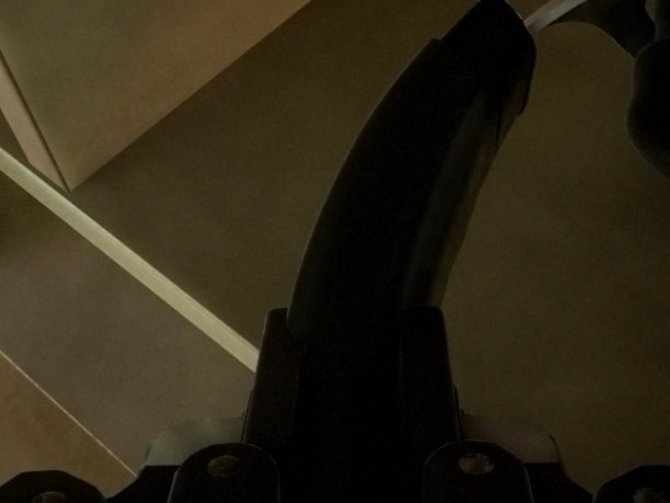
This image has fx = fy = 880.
the surface at (16, 286) range from camera ... 79 cm.
more distant of the surface at (22, 345) / the surface at (322, 18) ... The surface at (22, 345).
the surface at (166, 169) depth estimate ... 26 cm.
lens-to-surface at (67, 413) distance ... 74 cm.
farther from lens, the surface at (450, 24) or the surface at (10, 289) ... The surface at (10, 289).
Euclidean the surface at (166, 169)–the surface at (16, 286) ... 59 cm.
